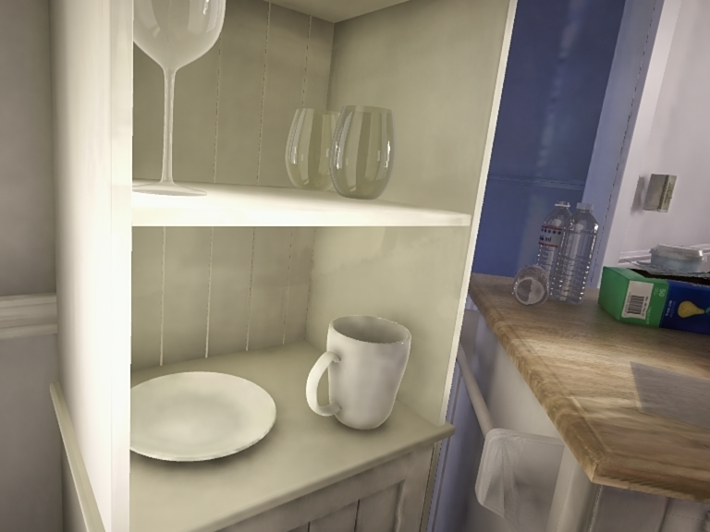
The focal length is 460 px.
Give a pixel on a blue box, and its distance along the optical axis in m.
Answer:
(622, 285), 0.870 m

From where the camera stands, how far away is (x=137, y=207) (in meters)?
0.281

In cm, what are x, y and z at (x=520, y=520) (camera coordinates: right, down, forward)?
(19.2, 29.8, 56.0)

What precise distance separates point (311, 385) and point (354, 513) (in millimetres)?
150

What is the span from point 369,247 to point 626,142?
3.834ft

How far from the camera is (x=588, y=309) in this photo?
92.6cm

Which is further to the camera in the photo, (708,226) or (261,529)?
(708,226)

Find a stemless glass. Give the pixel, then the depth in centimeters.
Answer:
[374,163], 52.5 centimeters

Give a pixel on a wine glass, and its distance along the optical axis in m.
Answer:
[183, 31], 0.346 m

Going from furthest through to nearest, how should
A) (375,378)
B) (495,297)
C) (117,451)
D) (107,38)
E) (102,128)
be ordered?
(495,297)
(375,378)
(117,451)
(102,128)
(107,38)

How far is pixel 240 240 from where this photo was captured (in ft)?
2.106

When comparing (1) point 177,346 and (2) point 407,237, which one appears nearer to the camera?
(2) point 407,237

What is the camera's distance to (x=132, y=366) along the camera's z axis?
582 millimetres

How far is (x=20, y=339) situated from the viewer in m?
0.521

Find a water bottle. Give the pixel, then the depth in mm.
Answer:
[582, 247], 922 mm

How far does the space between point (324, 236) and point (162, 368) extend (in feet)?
0.978

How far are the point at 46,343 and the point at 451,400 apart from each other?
93.8cm

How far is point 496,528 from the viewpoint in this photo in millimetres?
735

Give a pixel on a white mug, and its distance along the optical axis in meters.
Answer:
[372,371], 0.490 meters

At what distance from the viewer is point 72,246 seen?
0.396 metres

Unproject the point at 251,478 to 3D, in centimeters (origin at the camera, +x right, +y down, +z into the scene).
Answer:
(-9.5, 19.6, 41.7)

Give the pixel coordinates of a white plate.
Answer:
(248,412)

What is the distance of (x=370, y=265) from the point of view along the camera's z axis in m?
0.628
